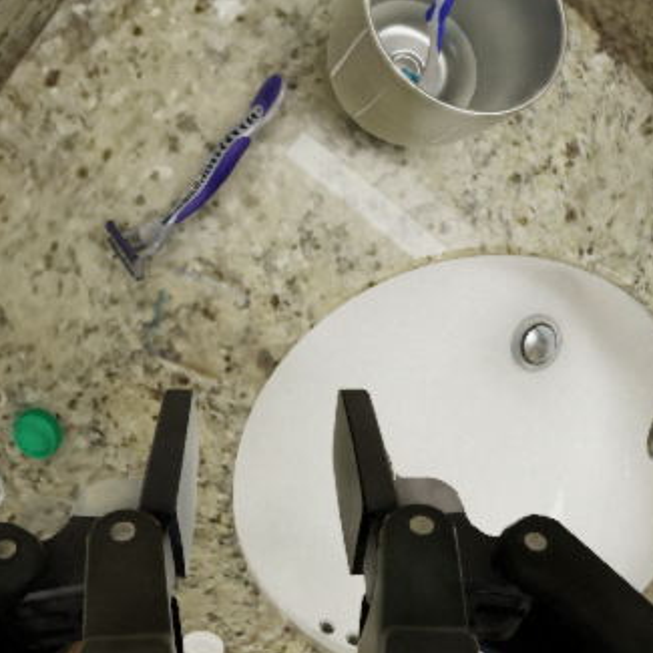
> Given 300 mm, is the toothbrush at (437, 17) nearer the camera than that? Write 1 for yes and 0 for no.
1
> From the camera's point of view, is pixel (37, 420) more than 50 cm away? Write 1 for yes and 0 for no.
0
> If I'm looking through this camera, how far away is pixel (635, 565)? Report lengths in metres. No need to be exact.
Roughly 0.44 m.
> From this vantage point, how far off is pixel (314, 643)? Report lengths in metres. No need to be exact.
Roughly 0.36 m.
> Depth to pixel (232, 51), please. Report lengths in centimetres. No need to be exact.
The camera is 25 cm from pixel (232, 51).
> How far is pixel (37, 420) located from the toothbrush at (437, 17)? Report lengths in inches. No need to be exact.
Looks like 12 in.
